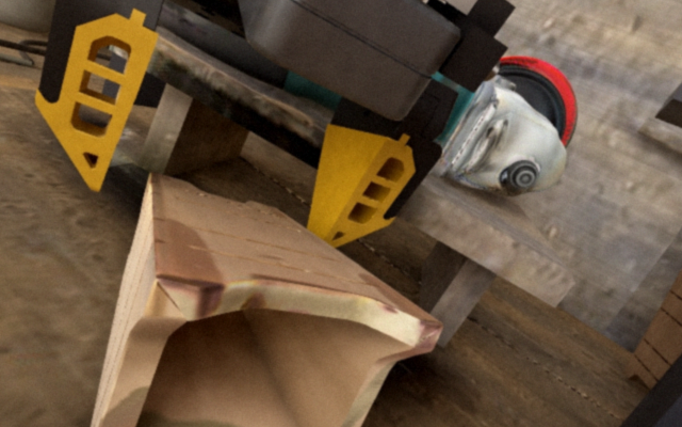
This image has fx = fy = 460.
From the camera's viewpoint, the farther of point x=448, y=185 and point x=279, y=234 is point x=448, y=185.
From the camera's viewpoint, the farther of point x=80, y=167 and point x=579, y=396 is point x=579, y=396.
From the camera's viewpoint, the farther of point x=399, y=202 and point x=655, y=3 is point x=655, y=3.
